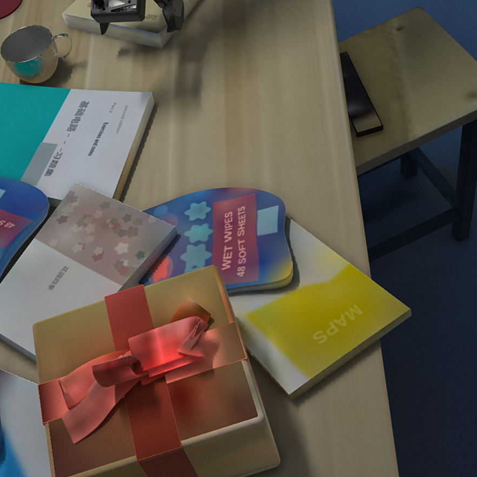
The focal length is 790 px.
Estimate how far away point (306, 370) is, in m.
0.822
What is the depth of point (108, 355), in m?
0.757
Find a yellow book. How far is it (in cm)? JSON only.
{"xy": [344, 298], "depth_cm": 86.2}
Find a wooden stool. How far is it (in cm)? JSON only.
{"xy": [407, 58], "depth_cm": 145.9}
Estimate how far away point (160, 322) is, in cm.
77.0
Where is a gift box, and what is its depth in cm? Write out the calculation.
Pixel: (179, 380)
Edge pixels: (45, 428), (250, 363)
Apparent size = √((250 - 45)² + (428 - 363)²) = 215 px
True size ≈ 20.0 cm
Depth = focal length · true size / apparent size = 790 · 20.0 / 215 = 73.5 cm
